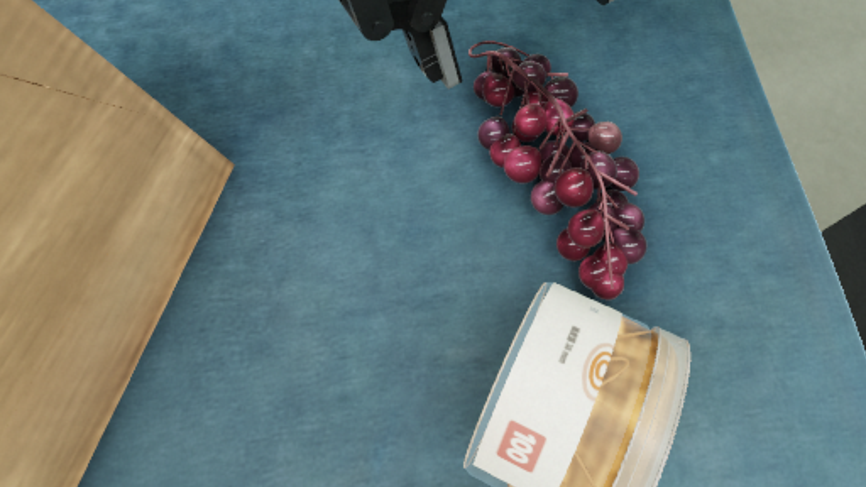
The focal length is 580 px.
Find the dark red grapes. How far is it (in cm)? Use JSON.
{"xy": [557, 115], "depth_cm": 29.9}
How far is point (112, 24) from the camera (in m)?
0.370
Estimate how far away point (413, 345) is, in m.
0.287
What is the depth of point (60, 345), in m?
0.241
